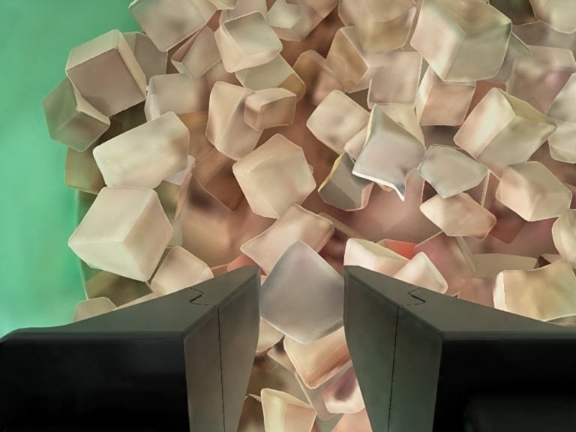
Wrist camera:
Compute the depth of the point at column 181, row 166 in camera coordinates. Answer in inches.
9.9 in.
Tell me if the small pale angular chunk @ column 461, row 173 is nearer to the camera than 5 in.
Nope.
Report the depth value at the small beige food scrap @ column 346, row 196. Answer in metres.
0.236 m.
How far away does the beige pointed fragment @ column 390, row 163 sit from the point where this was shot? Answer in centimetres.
21.7 cm.
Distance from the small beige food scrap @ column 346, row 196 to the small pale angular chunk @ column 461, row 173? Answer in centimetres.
4.6 cm.
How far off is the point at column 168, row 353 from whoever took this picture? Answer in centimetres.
8.6 cm.
